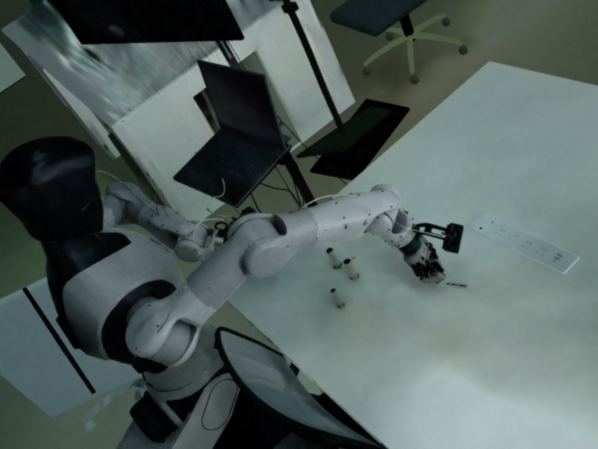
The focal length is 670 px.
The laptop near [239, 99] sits two hundred eight centimetres from the camera.
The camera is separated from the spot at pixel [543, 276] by one hundred fifty-eight centimetres.
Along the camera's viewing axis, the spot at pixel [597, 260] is one hundred fifty-five centimetres out.
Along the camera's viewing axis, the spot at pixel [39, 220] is one hundred thirty-seven centimetres out.
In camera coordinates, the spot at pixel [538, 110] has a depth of two hundred one centimetres.
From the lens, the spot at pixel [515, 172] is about one hundred eighty-six centimetres away.
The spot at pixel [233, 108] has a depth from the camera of two hundred fourteen centimetres.
